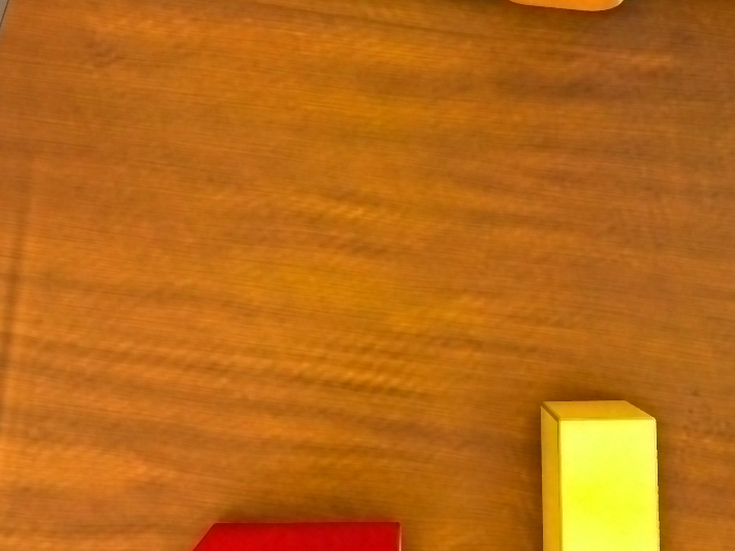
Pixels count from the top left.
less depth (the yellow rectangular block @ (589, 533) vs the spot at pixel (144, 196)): The yellow rectangular block @ (589, 533).
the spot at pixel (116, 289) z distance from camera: 246 mm.
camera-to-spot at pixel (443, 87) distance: 239 mm.
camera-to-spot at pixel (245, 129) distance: 243 mm.
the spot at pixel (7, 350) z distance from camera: 248 mm.
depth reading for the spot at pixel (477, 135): 238 mm.
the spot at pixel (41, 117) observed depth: 247 mm.
